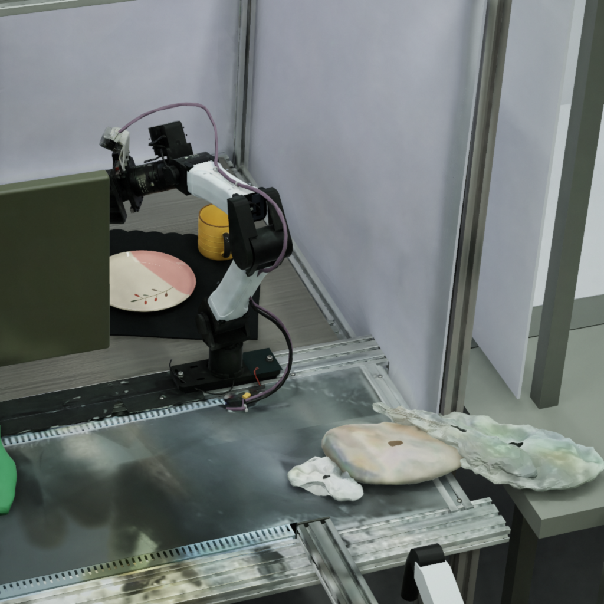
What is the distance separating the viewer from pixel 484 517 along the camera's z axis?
376.4 centimetres

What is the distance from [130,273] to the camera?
14.060 ft

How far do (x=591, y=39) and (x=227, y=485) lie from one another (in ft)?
3.262

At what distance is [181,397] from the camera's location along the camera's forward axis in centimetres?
397.5

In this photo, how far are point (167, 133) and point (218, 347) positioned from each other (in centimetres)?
40.3

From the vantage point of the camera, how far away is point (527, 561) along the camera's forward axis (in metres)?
4.233

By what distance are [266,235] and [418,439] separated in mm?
460

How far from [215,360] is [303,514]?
0.401 m

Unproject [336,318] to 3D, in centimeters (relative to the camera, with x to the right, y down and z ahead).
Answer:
(6.9, 3.3, 428.8)

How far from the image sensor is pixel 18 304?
3290 millimetres

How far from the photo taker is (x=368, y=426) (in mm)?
3868

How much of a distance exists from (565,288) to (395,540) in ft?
1.829

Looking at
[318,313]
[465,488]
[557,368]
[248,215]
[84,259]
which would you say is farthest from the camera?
[465,488]

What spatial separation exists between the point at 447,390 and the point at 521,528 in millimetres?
437

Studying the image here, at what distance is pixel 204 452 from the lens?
12.643ft

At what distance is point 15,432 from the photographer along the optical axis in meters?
3.867

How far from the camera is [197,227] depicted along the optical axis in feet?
14.609

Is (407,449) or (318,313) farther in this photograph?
(318,313)

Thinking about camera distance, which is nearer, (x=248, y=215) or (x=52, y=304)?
(x=52, y=304)

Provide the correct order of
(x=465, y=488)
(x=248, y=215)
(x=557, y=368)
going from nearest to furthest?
(x=248, y=215) → (x=557, y=368) → (x=465, y=488)

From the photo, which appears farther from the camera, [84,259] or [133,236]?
[133,236]

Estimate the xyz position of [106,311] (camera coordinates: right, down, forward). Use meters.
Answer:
(-0.304, 0.015, 3.357)

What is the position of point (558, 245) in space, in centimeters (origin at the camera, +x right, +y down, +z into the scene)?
(45.3, -10.0, 380.7)
